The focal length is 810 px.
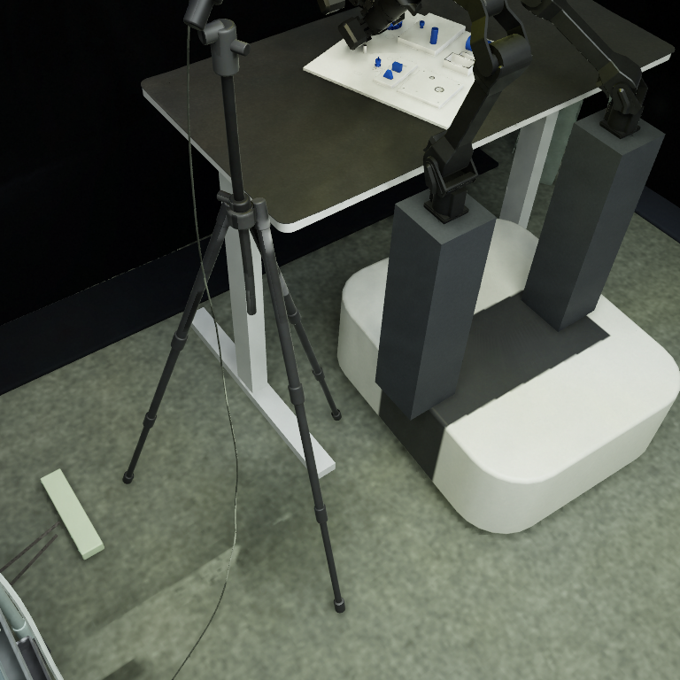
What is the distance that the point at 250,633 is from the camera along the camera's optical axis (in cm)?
189.9

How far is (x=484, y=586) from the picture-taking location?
199.5 cm

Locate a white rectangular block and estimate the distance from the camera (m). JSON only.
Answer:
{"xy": [73, 507], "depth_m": 2.057}

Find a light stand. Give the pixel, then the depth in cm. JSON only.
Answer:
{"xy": [197, 13], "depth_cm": 107.8}

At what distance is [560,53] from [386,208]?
1002mm

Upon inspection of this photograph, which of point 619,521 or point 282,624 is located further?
point 619,521

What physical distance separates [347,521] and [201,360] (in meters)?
0.68

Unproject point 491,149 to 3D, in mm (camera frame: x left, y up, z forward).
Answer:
(-589, 740, 3159)

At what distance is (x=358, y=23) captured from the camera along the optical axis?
1822mm

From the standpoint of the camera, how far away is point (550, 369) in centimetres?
206.4

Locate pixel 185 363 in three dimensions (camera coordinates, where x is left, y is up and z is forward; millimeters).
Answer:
(458, -70, 2414)

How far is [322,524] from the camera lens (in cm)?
178.2

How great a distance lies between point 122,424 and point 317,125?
1032 mm

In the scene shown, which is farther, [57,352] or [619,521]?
[57,352]

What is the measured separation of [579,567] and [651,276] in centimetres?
113.5

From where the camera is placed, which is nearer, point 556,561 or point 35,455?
point 556,561

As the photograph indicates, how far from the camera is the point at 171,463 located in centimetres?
219.0

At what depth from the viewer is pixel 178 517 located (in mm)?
2086

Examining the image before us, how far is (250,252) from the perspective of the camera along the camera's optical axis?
145.3 cm
